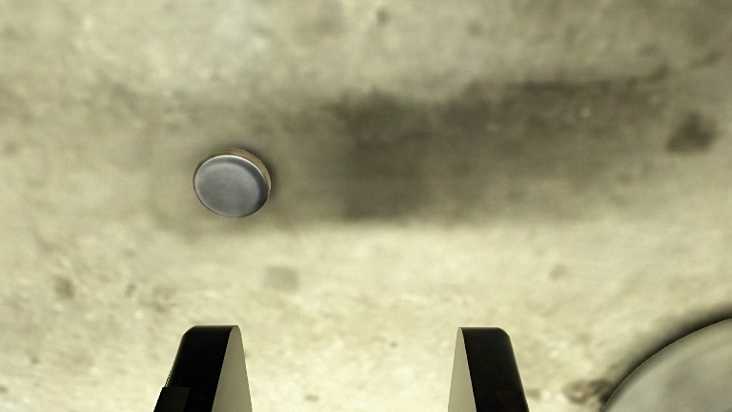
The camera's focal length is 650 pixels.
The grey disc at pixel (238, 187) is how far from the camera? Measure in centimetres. 13.1cm
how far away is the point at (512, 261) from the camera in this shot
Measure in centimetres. 14.6cm
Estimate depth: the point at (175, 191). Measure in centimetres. 13.5cm
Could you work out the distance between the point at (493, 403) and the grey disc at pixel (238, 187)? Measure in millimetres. 75mm
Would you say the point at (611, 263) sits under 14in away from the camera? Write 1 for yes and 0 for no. 1
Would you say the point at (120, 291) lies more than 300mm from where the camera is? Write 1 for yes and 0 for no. 0
